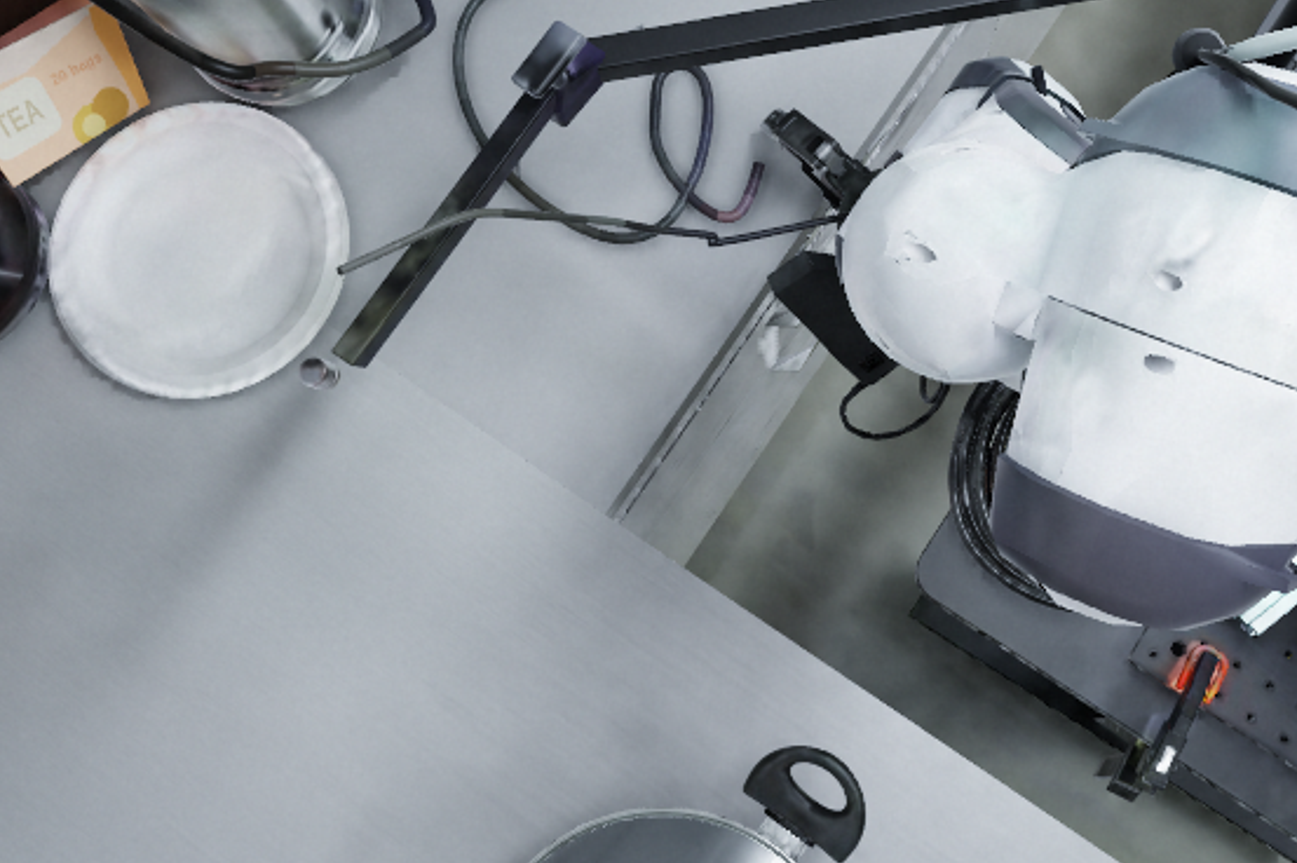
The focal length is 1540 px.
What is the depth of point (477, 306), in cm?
120.0
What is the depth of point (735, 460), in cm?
180.9
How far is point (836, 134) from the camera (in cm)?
122.3
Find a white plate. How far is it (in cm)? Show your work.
Location: (226, 254)
Edges: (89, 360), (309, 141)
Size in pixels = √((309 - 89)² + (360 - 141)²) = 310 px
Actual size ≈ 23.7 cm
Distance = focal length × actual size / size in pixels = 1540 × 23.7 / 310 = 117.7 cm
